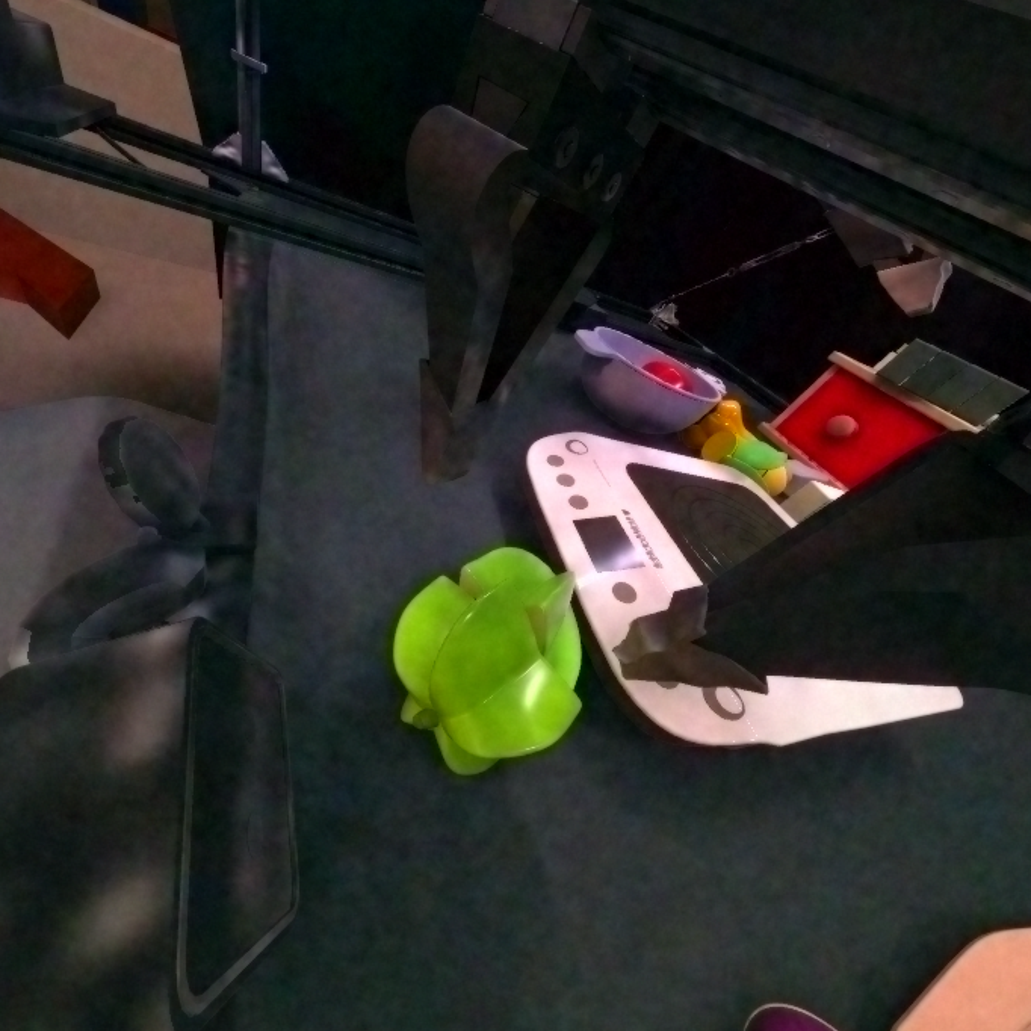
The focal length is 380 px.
From where this photo was taken, how far away is the grey-green block seen at column 968, row 387?
Answer:
about 337 mm
Do you know how wide the light green vegetable seen at column 479, row 674 is?
Answer:
about 40 mm
